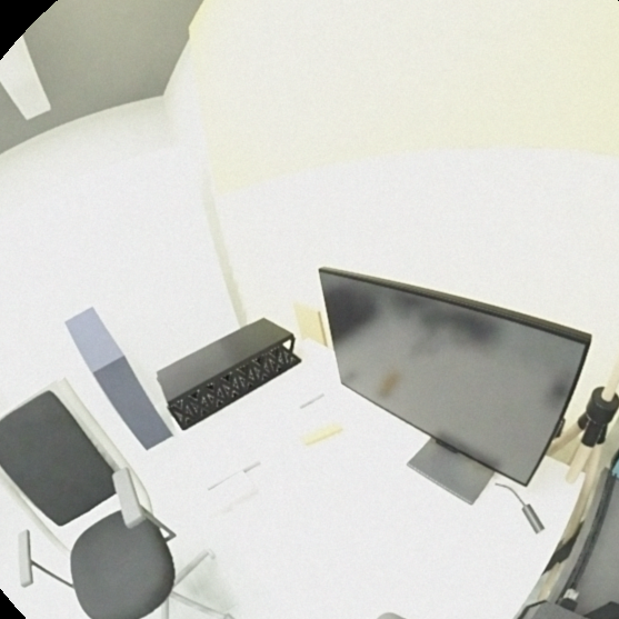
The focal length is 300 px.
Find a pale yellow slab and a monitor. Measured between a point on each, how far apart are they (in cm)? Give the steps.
Pale yellow slab: at (325, 433), depth: about 70.1 cm
Monitor: at (509, 359), depth: about 36.8 cm
Offset in the image plane: about 35.4 cm
Depth offset = 70.1 - 36.8 = 33.3 cm
Distance = sqrt(offset in the image plane^2 + depth offset^2) = sqrt(35.4^2 + 33.3^2) = 48.6 cm
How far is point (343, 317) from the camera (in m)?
0.644
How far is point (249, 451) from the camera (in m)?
0.696
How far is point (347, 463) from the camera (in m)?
0.629
